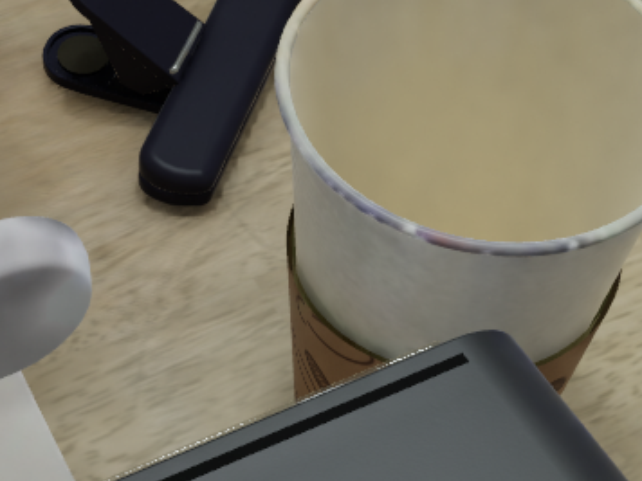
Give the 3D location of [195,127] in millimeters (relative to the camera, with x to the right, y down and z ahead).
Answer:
(-33, -30, 546)

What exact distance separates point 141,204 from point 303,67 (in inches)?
4.83

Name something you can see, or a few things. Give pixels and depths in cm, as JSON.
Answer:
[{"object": "black clip", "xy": [192, 148], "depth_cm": 54.1}, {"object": "paper cup", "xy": [455, 143], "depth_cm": 48.0}]

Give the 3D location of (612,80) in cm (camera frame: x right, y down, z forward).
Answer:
(6.4, -3.5, 44.8)

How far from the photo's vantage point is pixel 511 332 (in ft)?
1.37

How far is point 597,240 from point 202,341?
0.489 feet

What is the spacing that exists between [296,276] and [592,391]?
0.320 ft

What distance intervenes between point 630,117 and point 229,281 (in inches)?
4.99

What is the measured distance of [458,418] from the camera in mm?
240

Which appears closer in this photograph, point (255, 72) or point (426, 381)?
point (426, 381)

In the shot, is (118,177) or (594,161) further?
(118,177)

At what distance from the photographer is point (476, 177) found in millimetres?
486

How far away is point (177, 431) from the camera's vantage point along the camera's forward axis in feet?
1.62

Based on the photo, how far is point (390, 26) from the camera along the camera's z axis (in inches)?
17.79

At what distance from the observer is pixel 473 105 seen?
472mm

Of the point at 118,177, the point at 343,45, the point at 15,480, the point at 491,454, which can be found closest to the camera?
the point at 491,454

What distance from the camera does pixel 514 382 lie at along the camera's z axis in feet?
0.80

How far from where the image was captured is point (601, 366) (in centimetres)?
51.1
